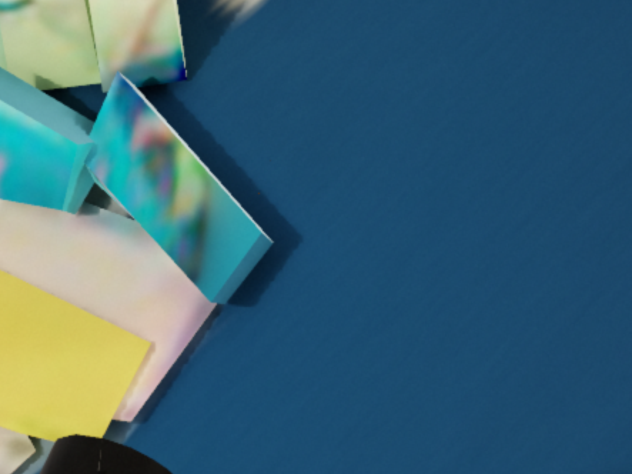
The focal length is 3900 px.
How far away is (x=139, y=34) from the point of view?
1.933m

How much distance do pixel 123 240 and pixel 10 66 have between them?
12.3cm

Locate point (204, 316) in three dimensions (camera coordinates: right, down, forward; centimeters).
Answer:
(-5.2, 3.7, 183.9)

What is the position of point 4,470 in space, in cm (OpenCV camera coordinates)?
(-14.1, 10.6, 177.4)

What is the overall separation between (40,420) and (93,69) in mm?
241

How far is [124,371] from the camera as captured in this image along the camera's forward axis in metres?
1.804

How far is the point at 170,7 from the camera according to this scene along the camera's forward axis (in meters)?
1.922

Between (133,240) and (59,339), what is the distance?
80mm

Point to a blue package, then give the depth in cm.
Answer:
[189,209], 185.0 cm

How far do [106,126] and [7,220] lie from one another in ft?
0.216

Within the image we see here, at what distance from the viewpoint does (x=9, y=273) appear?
1861mm

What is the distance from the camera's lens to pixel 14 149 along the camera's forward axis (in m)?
1.846

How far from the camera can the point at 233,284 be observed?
183.8 cm

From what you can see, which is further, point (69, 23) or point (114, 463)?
point (69, 23)

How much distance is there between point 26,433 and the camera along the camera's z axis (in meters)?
1.775

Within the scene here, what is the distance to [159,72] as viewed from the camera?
1952mm
